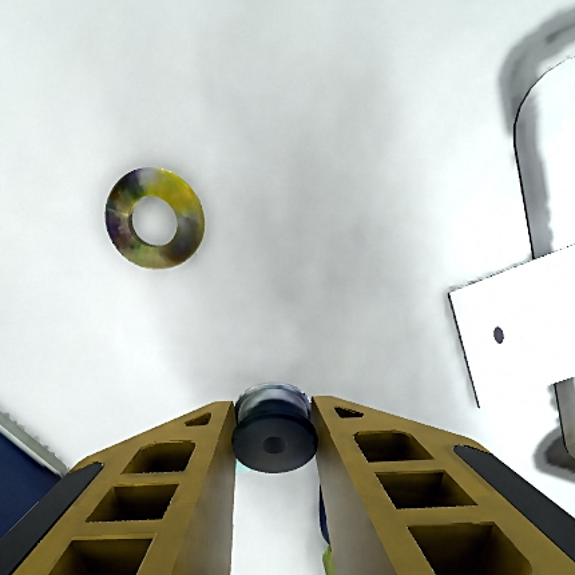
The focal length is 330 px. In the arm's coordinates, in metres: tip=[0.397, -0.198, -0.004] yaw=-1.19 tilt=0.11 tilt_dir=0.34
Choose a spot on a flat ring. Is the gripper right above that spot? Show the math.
Flat ring: at (186, 240)
Spot straight below the gripper: (267, 329)
Gap right in the image ~ -0.028 m
Gap up in the image ~ 0.040 m
Image right, in the arm's axes = (cos(yaw), sin(yaw)) = (cos(-1.19), sin(-1.19)) = (0.372, -0.928)
Image up, in the arm's axes = (-sin(yaw), cos(yaw)) = (0.928, 0.372)
Move = gap right * image right + gap up * image up = -0.028 * (0.372, -0.928) + 0.040 * (0.928, 0.372) = (0.027, 0.041) m
Target = tip + move = (0.397, -0.198) + (0.027, 0.041) = (0.424, -0.157) m
Distance to move = sqrt(0.027**2 + 0.041**2) = 0.049 m
Lined up (within 0.02 m)? 0.049 >= 0.02, so no
